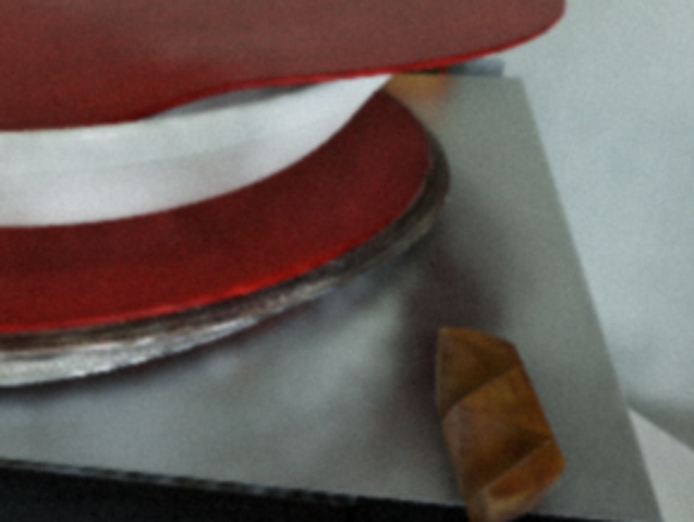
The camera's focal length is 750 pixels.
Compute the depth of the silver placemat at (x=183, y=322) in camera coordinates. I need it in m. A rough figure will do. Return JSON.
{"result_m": 0.28}
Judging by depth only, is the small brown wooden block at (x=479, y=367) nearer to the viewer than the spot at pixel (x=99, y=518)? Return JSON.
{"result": false}
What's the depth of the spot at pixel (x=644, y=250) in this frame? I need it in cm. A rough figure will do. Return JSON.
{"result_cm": 67}
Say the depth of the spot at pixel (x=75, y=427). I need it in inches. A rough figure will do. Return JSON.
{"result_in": 9}
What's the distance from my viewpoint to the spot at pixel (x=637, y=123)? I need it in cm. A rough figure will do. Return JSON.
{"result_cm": 62}
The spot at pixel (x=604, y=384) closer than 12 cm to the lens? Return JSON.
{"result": false}
